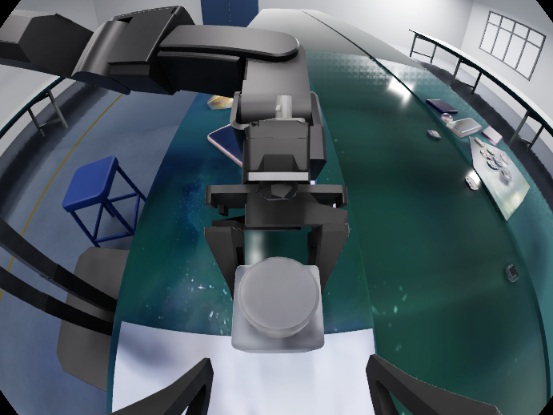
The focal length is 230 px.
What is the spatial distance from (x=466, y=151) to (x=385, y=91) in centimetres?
35.7

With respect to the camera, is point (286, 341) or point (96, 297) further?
point (96, 297)

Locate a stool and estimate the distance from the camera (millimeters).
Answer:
(94, 188), 767 millimeters

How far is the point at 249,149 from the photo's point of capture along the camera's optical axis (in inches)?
3.37

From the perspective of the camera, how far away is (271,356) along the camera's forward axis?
225 millimetres

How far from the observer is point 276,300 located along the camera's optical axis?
103 mm

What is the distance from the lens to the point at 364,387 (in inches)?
7.70

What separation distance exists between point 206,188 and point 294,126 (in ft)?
0.30

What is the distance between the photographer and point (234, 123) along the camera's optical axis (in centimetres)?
16.8

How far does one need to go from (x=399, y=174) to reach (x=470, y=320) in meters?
0.31

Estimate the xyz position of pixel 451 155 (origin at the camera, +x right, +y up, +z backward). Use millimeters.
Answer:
(465, 140, -472)

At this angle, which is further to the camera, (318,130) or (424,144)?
(424,144)

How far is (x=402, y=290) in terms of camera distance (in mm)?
275

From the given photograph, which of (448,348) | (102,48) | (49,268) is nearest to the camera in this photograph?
(102,48)

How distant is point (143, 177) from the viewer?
1435mm

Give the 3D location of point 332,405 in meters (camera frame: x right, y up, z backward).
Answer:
(0.063, -0.224, -0.185)

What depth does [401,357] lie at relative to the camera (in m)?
0.22

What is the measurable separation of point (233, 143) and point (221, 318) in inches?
12.89
